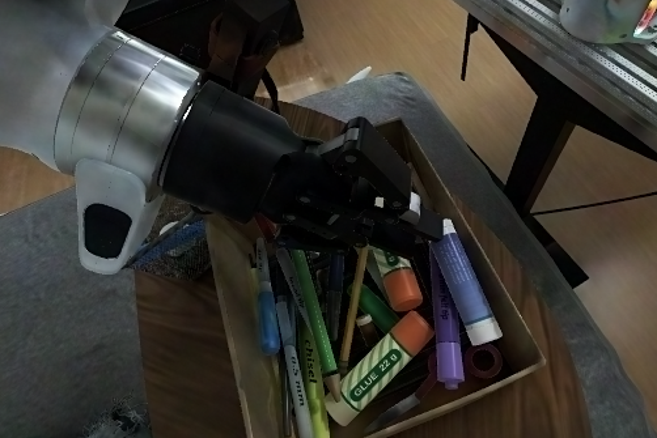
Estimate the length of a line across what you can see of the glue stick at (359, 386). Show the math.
True size: about 7.6 cm
Endpoints: (331, 415), (401, 345)
Size in the image = sqrt((401 - 331)^2 + (415 - 345)^2) = 99 px
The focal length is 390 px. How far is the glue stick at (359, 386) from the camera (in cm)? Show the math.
Depth = focal length * true size / size in the image = 390 * 7.6 / 99 = 29.9 cm
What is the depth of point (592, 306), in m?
1.19
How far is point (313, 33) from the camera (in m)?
2.01
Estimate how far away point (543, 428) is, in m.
0.32
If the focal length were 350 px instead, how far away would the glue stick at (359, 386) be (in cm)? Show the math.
Depth = focal length * true size / size in the image = 350 * 7.6 / 99 = 26.9 cm
